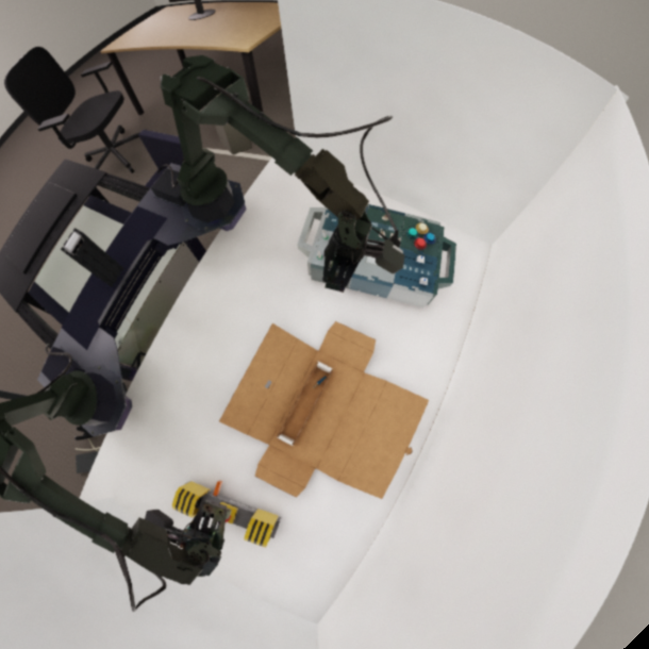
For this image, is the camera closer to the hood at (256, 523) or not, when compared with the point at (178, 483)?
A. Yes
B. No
A. Yes
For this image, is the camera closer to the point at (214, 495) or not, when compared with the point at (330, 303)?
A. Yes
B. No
A. Yes
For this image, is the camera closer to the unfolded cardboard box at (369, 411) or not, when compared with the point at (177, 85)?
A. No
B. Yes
A. No
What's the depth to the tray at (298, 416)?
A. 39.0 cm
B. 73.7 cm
B. 73.7 cm
